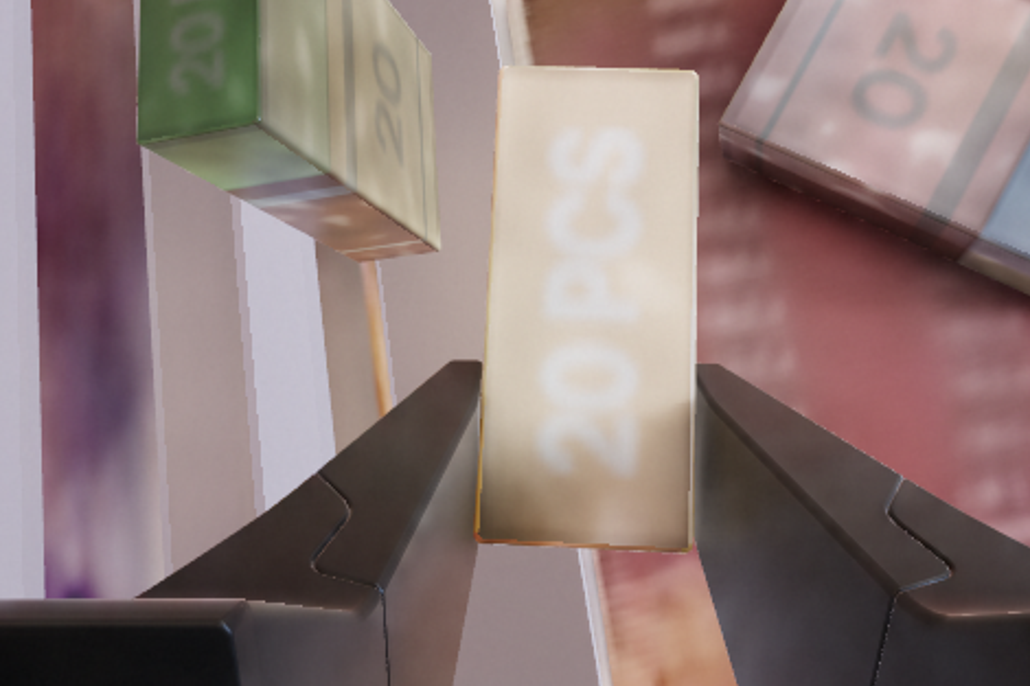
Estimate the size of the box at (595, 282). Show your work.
Physical size ≈ 5.4 cm
Edges: (583, 547), (605, 68)
Apparent size = √((605 - 583)² + (547 - 68)²) = 480 px
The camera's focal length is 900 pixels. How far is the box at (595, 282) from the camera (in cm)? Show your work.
Distance from the camera = focal length · physical size / apparent size = 900 · 5.4 / 480 = 10.1 cm
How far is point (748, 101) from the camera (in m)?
0.20
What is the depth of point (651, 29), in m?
0.24
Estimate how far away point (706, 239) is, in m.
0.23
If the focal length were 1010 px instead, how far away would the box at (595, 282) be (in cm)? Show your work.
Distance from the camera = focal length · physical size / apparent size = 1010 · 5.4 / 480 = 11.4 cm
